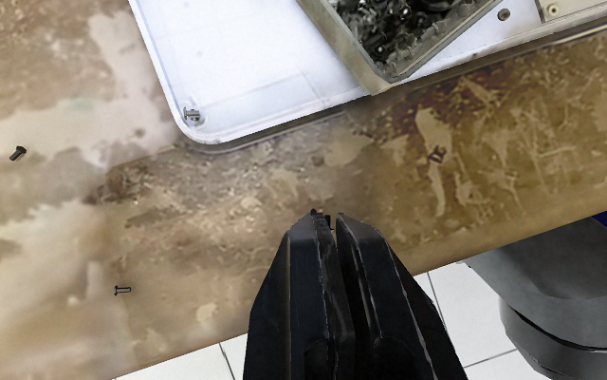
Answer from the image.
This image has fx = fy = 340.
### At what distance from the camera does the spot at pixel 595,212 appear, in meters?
I'd say 0.140 meters.

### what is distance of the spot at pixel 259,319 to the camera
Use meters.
Approximately 0.064 meters.

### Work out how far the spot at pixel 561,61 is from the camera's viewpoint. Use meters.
It's 0.136 meters away.

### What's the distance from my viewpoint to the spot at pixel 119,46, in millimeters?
Its depth is about 131 millimeters.

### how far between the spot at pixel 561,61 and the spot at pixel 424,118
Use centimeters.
Looks like 6.0 centimeters.

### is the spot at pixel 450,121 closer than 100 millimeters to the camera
nope

